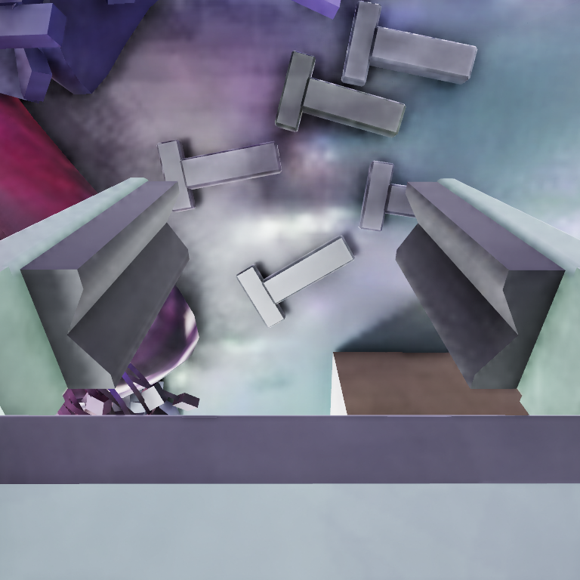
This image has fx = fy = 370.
how far to strafe and how far to raise or lower to aim at the point at [227, 158]
=> Left 2.3 cm, up 0.8 cm.
What distance lies between the point at [336, 103] and the tips of the gripper?
=> Approximately 5.5 cm.
Robot self-check: advance 3 cm in gripper direction; still short of the point at [66, 91]? Return a boolean.
=> True
